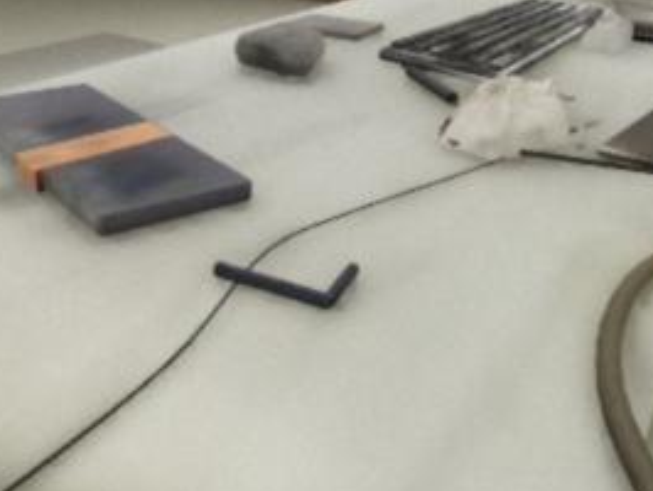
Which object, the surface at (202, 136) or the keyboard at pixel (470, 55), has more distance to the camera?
the keyboard at pixel (470, 55)
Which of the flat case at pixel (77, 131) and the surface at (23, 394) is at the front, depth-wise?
the surface at (23, 394)
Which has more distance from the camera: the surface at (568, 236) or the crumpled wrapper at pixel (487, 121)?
the crumpled wrapper at pixel (487, 121)
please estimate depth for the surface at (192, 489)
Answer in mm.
167 mm
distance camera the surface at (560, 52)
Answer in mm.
656 mm
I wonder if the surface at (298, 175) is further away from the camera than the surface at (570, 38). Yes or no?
no
